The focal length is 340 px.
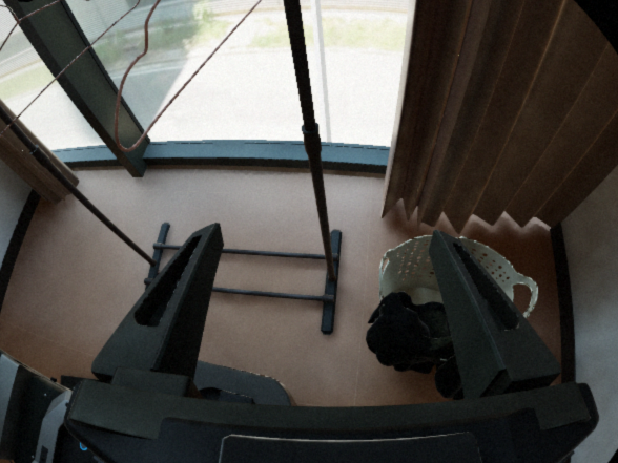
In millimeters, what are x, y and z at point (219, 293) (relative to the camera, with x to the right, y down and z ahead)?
(-326, 222, 1200)

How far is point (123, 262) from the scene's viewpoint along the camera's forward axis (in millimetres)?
1298

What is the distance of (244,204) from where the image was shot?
4.454ft

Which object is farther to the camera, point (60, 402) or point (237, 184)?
point (237, 184)

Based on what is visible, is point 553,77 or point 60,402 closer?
point 60,402

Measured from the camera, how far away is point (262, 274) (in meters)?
1.22

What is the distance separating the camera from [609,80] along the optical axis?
55.9 cm

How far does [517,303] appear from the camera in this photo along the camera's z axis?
1063 mm

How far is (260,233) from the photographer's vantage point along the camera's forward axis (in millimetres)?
1291

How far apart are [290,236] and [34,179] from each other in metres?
1.32

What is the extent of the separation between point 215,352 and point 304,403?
1.144ft

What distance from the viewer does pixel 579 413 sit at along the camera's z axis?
46mm

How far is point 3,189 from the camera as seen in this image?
1278 millimetres

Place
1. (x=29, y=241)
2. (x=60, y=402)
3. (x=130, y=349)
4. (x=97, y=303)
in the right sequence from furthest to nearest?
(x=29, y=241) → (x=97, y=303) → (x=60, y=402) → (x=130, y=349)

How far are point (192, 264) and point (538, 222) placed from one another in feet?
4.81

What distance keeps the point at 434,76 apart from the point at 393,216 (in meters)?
0.63

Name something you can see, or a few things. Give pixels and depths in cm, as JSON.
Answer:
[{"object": "wire hanger", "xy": [146, 26], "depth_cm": 26.9}, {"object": "black shirt", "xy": [405, 313], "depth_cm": 75.1}]

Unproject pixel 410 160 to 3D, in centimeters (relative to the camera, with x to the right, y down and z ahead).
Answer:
(33.2, -23.7, 108.2)
